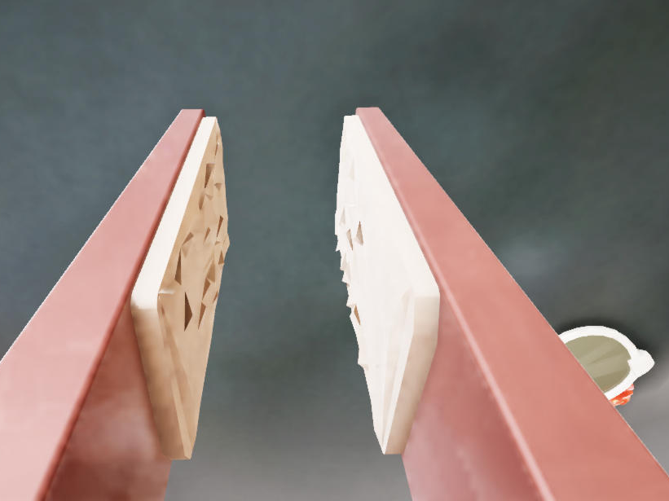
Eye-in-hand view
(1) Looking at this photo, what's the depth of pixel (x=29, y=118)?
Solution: Around 144 millimeters.
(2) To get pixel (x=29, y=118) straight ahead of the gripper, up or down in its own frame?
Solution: Shift down.
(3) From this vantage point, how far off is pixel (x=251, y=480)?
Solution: Somewhere near 267 millimeters.
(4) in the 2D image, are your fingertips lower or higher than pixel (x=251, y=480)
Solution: The fingertips are higher in the 2D image.
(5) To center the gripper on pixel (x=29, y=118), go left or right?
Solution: I'd say left.
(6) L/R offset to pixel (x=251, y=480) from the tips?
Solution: It's 20 millimeters left.
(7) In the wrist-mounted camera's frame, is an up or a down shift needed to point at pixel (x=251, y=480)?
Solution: Nudge it down.
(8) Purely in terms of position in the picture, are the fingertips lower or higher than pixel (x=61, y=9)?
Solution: In the picture, the fingertips appear lower than pixel (x=61, y=9).
